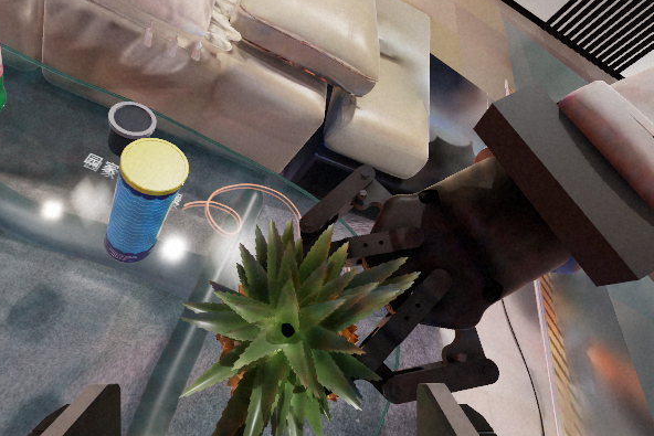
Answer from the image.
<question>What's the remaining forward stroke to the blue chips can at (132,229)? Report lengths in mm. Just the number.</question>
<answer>343</answer>
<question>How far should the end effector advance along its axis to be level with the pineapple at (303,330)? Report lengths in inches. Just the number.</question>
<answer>2.0</answer>
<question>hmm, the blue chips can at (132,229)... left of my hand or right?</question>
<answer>left</answer>
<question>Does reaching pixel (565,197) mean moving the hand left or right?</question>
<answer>right</answer>
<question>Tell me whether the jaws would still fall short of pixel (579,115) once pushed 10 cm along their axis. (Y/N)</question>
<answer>N.</answer>
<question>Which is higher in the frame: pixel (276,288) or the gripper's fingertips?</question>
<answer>Pixel (276,288).</answer>
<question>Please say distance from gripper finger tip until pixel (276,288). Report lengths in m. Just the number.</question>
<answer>0.074</answer>
